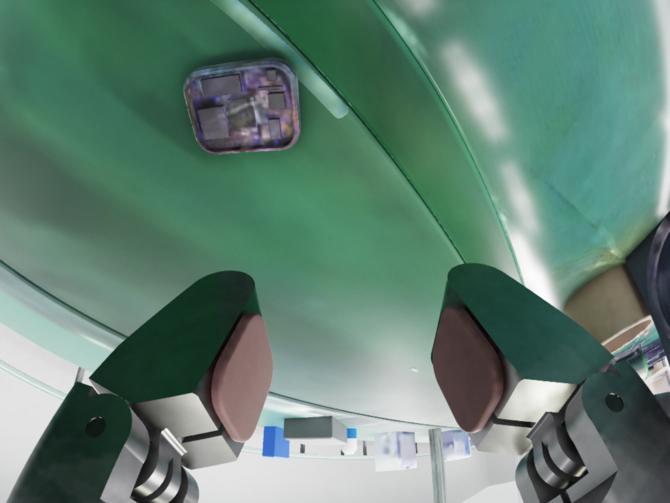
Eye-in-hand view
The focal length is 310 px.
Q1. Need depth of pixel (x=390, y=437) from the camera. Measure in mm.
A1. 845

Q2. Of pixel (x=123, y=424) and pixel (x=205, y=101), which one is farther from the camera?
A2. pixel (x=205, y=101)

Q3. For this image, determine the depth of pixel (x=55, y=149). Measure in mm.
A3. 110

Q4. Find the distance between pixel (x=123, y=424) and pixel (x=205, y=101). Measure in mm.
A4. 106

